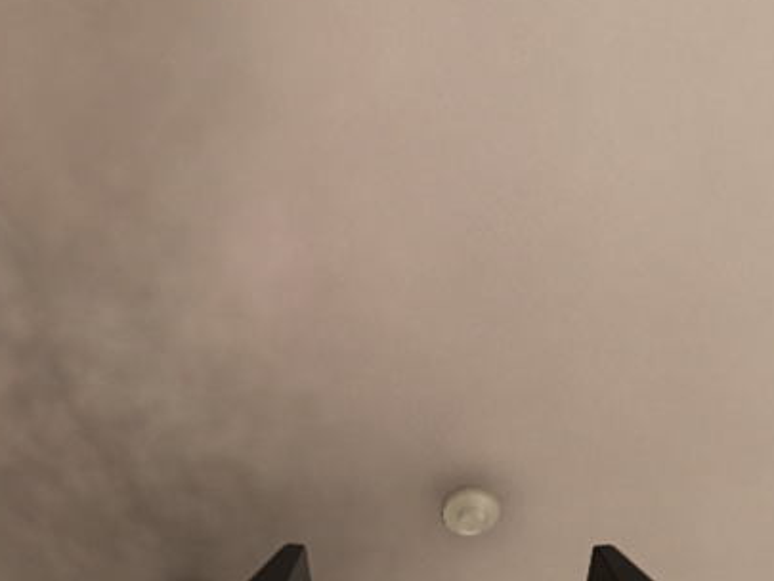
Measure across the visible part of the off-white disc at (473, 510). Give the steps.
Actual size ≈ 1.3 cm
Endpoints: (439, 510), (498, 510)
Size in pixels = 498 − 439 = 59 px
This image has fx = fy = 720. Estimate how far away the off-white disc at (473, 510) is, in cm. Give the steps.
Distance from the camera = focal length × actual size ÷ size in pixels = 720 × 1.3 ÷ 59 = 15.9 cm
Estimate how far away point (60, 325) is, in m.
0.14
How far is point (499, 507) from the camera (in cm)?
16.2
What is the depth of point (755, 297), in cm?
14.3
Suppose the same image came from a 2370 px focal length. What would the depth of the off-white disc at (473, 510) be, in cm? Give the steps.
Distance from the camera = focal length × actual size ÷ size in pixels = 2370 × 1.3 ÷ 59 = 52.2 cm
